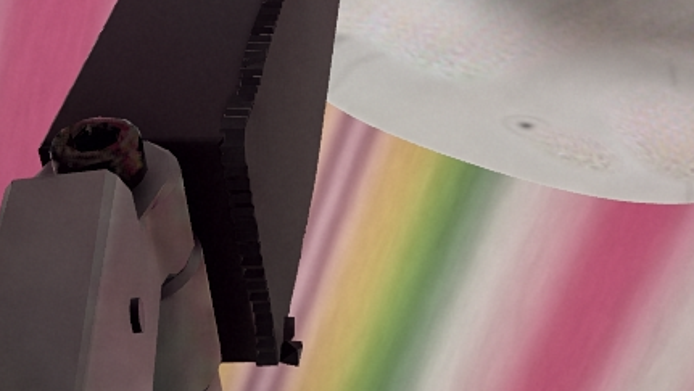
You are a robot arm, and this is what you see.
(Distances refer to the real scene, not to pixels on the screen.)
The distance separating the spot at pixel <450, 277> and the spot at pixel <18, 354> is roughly 26.3 cm.
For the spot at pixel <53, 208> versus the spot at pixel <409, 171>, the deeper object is the spot at pixel <409, 171>.
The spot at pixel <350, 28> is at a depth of 16.8 cm.
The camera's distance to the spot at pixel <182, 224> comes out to 7.8 cm.
